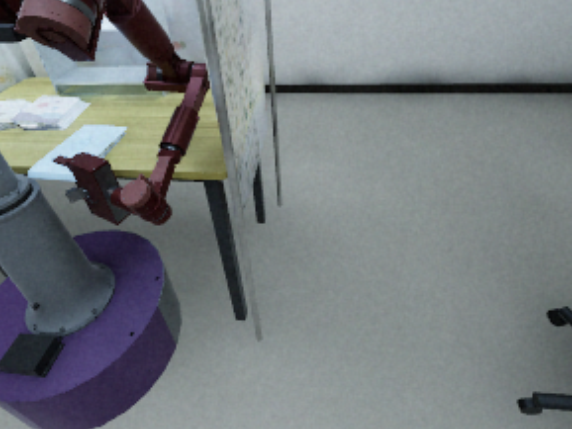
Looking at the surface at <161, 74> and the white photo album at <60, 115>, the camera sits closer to the surface at <161, 74>.
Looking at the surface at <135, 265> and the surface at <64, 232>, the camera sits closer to the surface at <64, 232>.
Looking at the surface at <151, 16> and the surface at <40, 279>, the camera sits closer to the surface at <151, 16>.
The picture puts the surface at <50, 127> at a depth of 97.2cm.
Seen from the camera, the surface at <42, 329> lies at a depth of 98.6cm.
